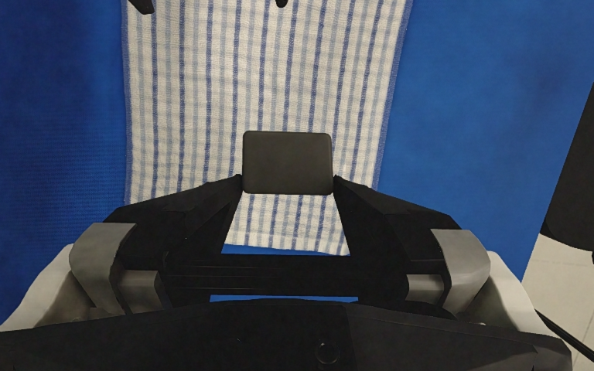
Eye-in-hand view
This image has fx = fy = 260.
The distance separating the black rectangular box at (290,166) and the surface at (574,43) is roughly 34.3 centimeters.
Measured in 3D, the distance from the surface at (525,369) to the surface at (452,49) is 29.8 centimeters.
From the lens, the black rectangular box at (290,166) is about 15.6 centimeters away.
The distance between the lens and the surface at (172,87) is 26.8 centimeters.
The Euclidean distance from the surface at (172,87) to the surface at (66,221) measures 19.7 centimeters.
